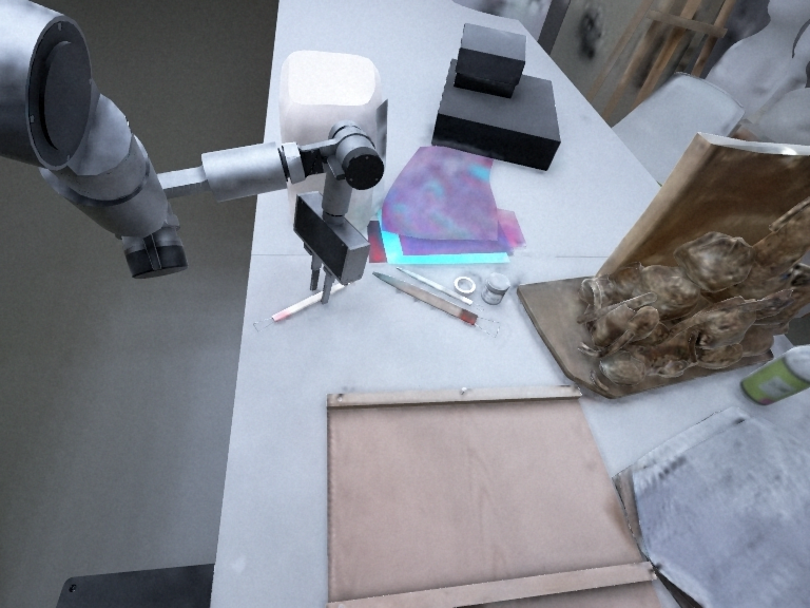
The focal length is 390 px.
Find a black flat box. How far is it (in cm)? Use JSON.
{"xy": [458, 115], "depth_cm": 112.6}
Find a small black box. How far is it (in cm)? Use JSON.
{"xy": [479, 61], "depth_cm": 116.4}
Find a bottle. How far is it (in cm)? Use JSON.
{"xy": [790, 380], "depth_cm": 70.0}
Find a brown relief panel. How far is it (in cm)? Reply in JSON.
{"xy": [639, 319], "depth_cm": 67.1}
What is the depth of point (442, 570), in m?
0.533
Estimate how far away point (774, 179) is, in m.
0.691
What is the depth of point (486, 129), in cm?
112.5
